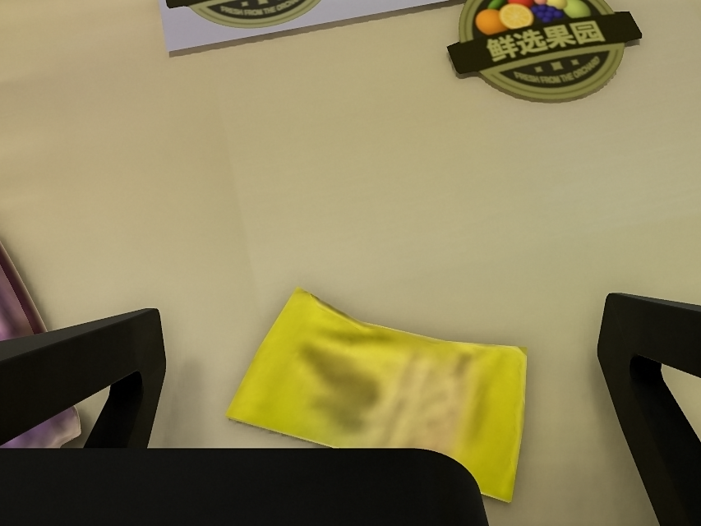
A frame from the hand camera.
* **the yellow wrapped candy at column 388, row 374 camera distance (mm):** 138
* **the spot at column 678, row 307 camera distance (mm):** 101
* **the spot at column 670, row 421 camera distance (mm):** 111
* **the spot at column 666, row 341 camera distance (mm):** 105
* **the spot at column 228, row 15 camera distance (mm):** 192
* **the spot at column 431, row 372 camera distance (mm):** 138
